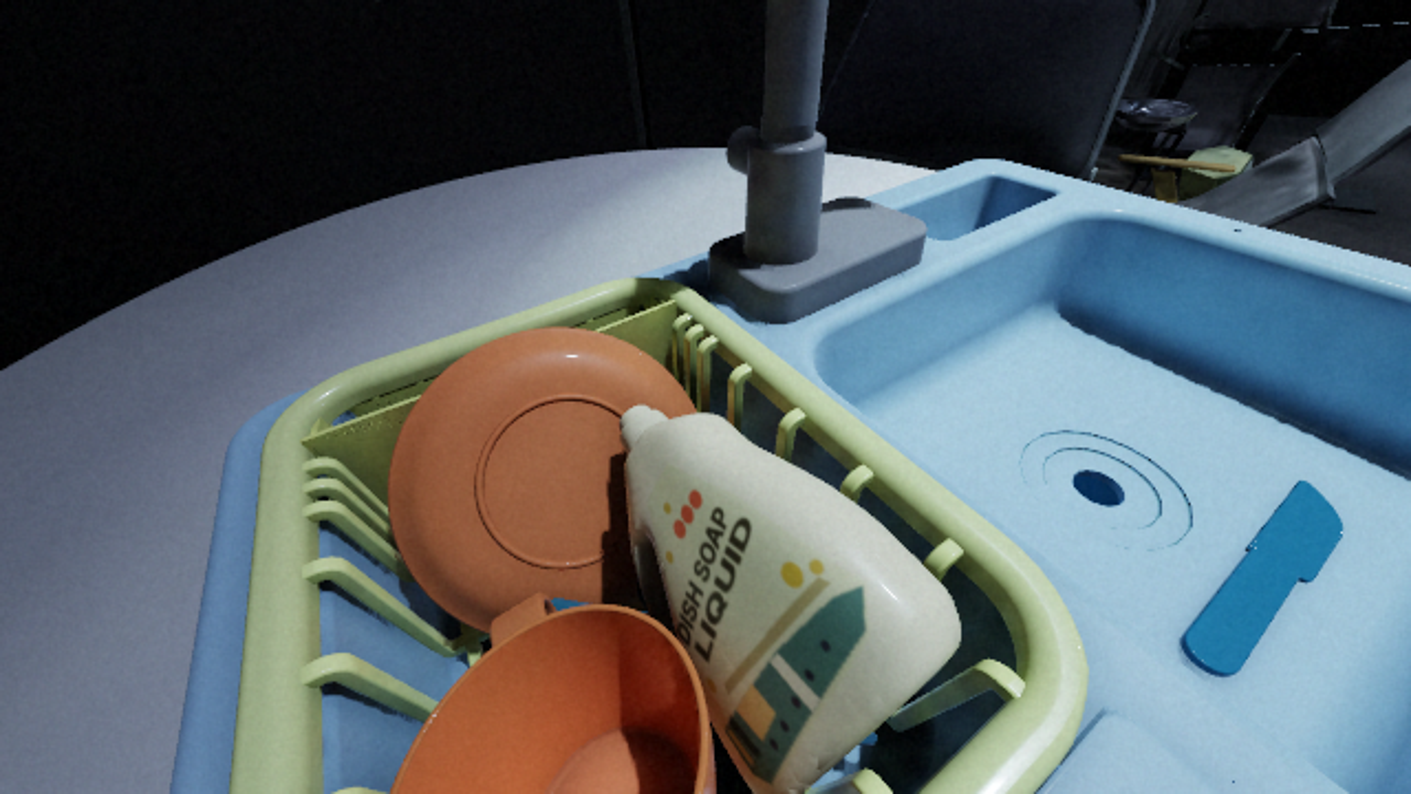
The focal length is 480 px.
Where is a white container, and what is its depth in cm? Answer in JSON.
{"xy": [792, 660], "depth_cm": 8.8}
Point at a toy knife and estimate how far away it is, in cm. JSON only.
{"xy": [1220, 638], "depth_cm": 14.2}
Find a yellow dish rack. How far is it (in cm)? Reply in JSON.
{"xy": [360, 473], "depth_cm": 14.8}
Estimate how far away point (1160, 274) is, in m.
0.226
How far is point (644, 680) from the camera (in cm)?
11.3
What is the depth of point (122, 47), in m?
0.574
